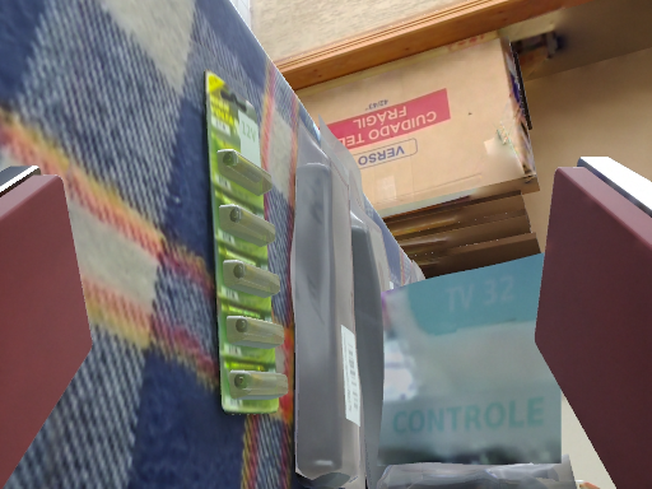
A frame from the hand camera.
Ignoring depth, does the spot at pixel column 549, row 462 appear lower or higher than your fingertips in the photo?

In the photo, the spot at pixel column 549, row 462 appears lower than the fingertips.

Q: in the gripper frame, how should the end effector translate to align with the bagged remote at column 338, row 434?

Correction is 0.7 cm to the right and 16.4 cm down.

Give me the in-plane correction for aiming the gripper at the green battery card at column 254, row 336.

Just 2.9 cm to the left and 10.5 cm down.

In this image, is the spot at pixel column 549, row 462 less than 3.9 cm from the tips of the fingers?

No.

